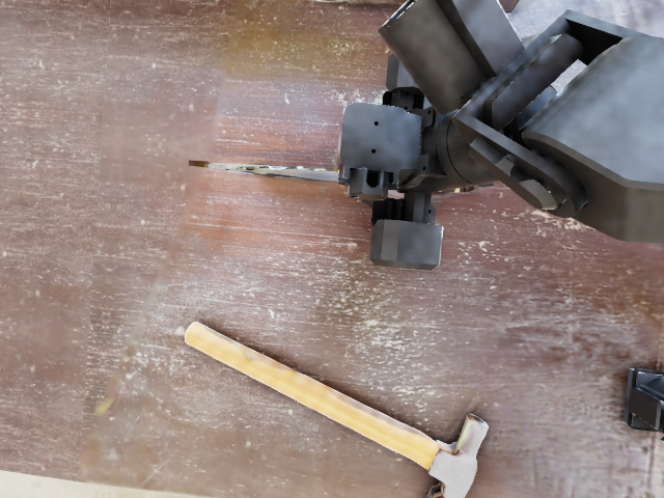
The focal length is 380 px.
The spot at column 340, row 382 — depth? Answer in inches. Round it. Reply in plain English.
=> In camera coordinates, the spot at column 340, row 382 has a depth of 18 inches.
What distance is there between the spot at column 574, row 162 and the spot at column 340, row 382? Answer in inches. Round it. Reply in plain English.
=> The spot at column 574, row 162 and the spot at column 340, row 382 are 14 inches apart.
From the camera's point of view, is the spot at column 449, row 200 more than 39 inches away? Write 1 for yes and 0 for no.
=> 0
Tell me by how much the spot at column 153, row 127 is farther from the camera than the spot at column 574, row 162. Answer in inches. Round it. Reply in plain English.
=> Along the optical axis, the spot at column 153, row 127 is offset behind the spot at column 574, row 162 by 12 inches.
